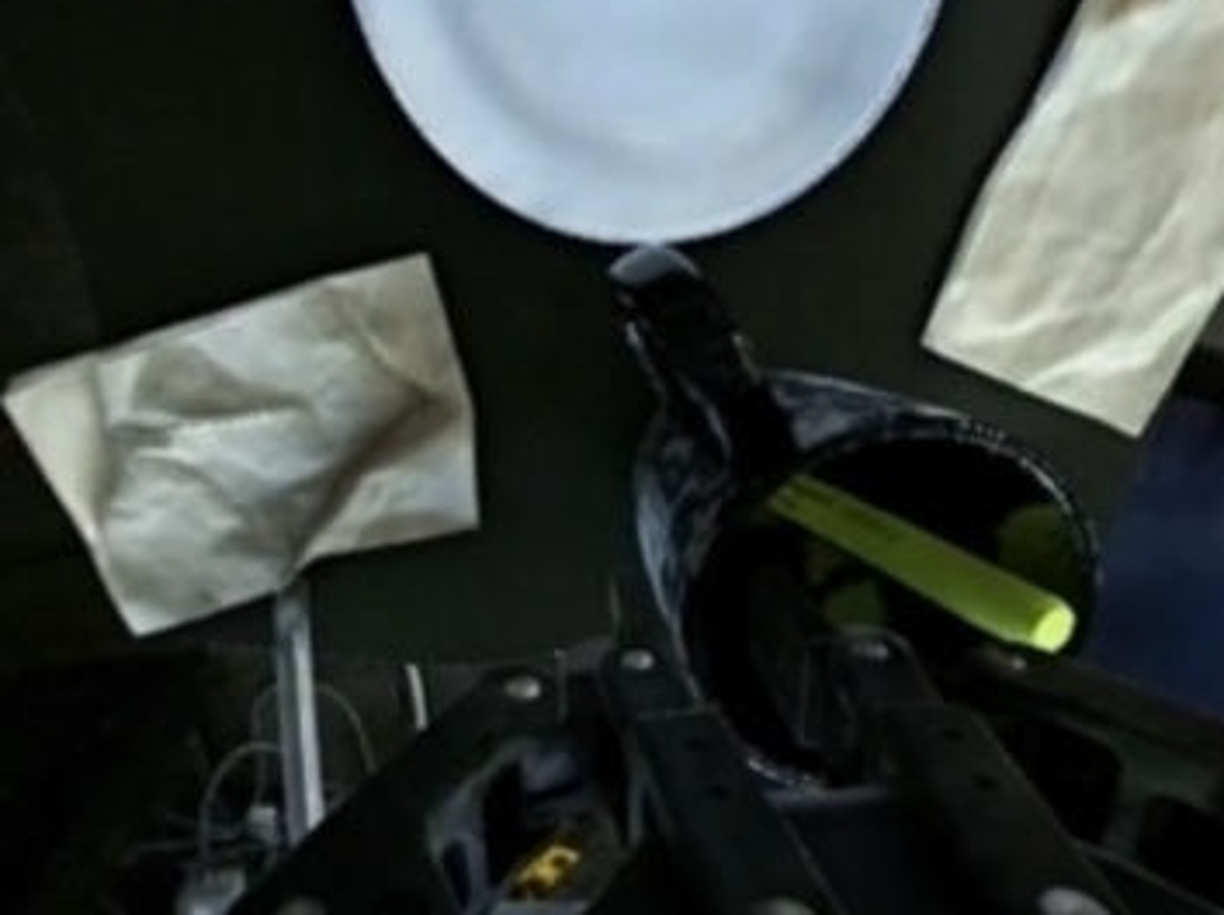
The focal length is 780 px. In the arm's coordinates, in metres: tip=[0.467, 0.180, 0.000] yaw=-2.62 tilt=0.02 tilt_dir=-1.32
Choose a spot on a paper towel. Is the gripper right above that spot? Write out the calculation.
Paper towel: at (1132, 136)
Going straight down, the gripper lands at: (634, 490)
Gap right in the image: about 0.186 m
Gap up in the image: about 0.104 m
Image right, in the arm's axes = (cos(yaw), sin(yaw)) = (cos(-2.62), sin(-2.62)) = (-0.867, -0.498)
Image up, in the arm's axes = (-sin(yaw), cos(yaw)) = (0.498, -0.867)
Move = gap right * image right + gap up * image up = 0.186 * (-0.867, -0.498) + 0.104 * (0.498, -0.867) = (-0.109, -0.183) m
Target = tip + move = (0.467, 0.180) + (-0.109, -0.183) = (0.358, -0.003) m
Length of the move = sqrt((-0.109)^2 + (-0.183)^2) = 0.213 m
Lined up (within 0.02 m)? 0.213 >= 0.02, so no
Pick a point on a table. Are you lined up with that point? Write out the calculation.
Table: at (296, 698)
Going straight down, the gripper lands at: (634, 490)
Gap right in the image: about -0.123 m
Gap up in the image: about -0.074 m
Image right, in the arm's axes = (cos(yaw), sin(yaw)) = (cos(-2.62), sin(-2.62)) = (-0.867, -0.498)
Image up, in the arm's axes = (-sin(yaw), cos(yaw)) = (0.498, -0.867)
Move = gap right * image right + gap up * image up = -0.123 * (-0.867, -0.498) + (-0.074) * (0.498, -0.867) = (0.070, 0.125) m
Target = tip + move = (0.467, 0.180) + (0.070, 0.125) = (0.537, 0.305) m
Length of the move = sqrt(0.070^2 + 0.125^2) = 0.143 m
Lined up (within 0.02 m)? 0.143 >= 0.02, so no
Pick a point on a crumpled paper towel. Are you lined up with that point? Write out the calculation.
Crumpled paper towel: at (199, 476)
Going straight down, the gripper lands at: (634, 490)
Gap right in the image: about -0.159 m
Gap up in the image: about 0.001 m
Image right, in the arm's axes = (cos(yaw), sin(yaw)) = (cos(-2.62), sin(-2.62)) = (-0.867, -0.498)
Image up, in the arm's axes = (-sin(yaw), cos(yaw)) = (0.498, -0.867)
Move = gap right * image right + gap up * image up = -0.159 * (-0.867, -0.498) + 0.001 * (0.498, -0.867) = (0.138, 0.078) m
Target = tip + move = (0.467, 0.180) + (0.138, 0.078) = (0.605, 0.258) m
Length of the move = sqrt(0.138^2 + 0.078^2) = 0.159 m
Lined up (within 0.02 m)? 0.159 >= 0.02, so no
